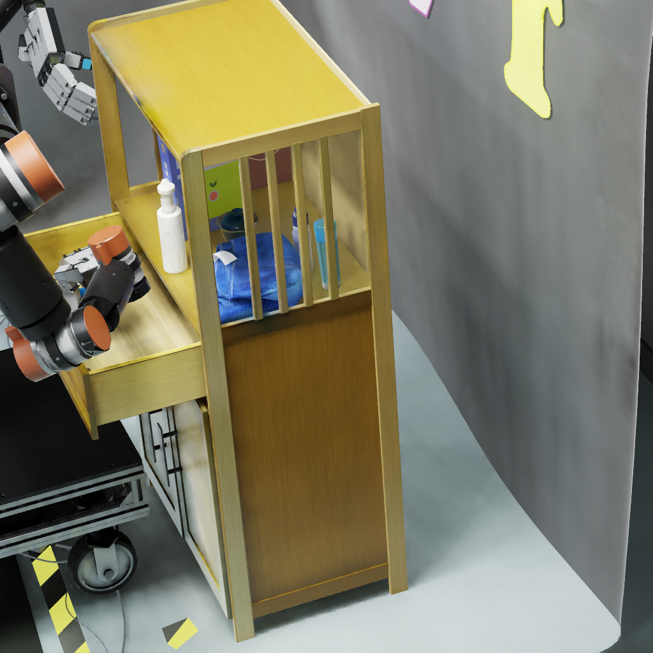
Operator: Between the white pump bottle at pixel [166, 216] and the spot at [57, 242], what's the distance in m? Roughly is fine.
Robot: ~0.4 metres.
Operator: which is deeper the spot at [45, 290] or the spot at [57, 242]
Robot: The spot at [57, 242].
Operator: How far from the camera would you say the white pump bottle at pixel [166, 216] is in m? Roughly is fine.
Robot: ~4.3 metres.
